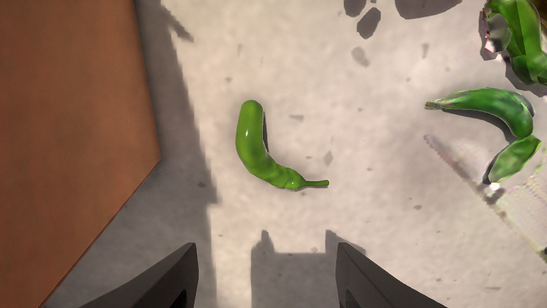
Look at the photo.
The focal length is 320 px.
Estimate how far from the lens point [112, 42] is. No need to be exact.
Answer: About 16 cm.
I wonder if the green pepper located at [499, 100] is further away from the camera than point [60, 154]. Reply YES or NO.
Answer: YES
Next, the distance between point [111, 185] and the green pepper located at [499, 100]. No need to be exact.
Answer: Roughly 23 cm in a straight line.
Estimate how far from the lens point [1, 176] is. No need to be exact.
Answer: Roughly 10 cm from the viewpoint.
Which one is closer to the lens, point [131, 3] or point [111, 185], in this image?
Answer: Looks like point [111, 185].
